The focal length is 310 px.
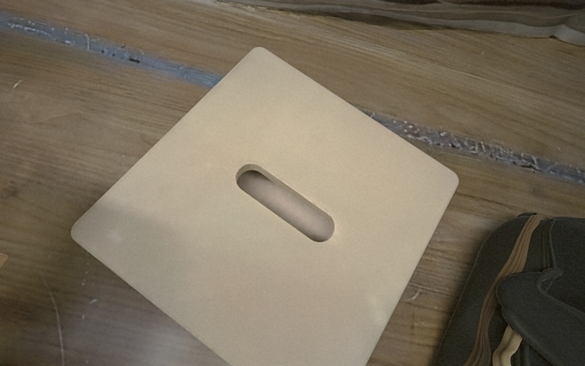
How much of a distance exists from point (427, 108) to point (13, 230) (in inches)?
15.50

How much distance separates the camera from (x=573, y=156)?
33.7 centimetres

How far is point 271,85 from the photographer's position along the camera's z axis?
0.613 ft

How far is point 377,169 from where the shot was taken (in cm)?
17.6

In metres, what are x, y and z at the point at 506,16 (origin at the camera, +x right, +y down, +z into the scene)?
(0.254, -0.197, 0.369)

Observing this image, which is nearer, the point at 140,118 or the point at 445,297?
the point at 445,297

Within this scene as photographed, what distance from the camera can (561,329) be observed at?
0.626 ft

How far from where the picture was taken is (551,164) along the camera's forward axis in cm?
32.9

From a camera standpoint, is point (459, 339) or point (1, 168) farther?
point (1, 168)

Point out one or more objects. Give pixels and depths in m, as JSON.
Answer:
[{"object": "pale wooden box", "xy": [388, 191], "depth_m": 0.172}]

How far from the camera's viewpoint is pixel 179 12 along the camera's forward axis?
13.34 inches

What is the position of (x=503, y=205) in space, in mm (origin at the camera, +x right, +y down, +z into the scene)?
(207, 22, 306)

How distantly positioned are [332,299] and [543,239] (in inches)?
7.09

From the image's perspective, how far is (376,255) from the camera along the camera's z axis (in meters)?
0.159

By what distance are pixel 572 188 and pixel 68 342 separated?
1.557 ft

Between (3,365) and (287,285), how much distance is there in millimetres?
222

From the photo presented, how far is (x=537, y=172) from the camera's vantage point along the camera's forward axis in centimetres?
32.4

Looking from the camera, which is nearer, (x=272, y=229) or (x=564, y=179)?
(x=272, y=229)
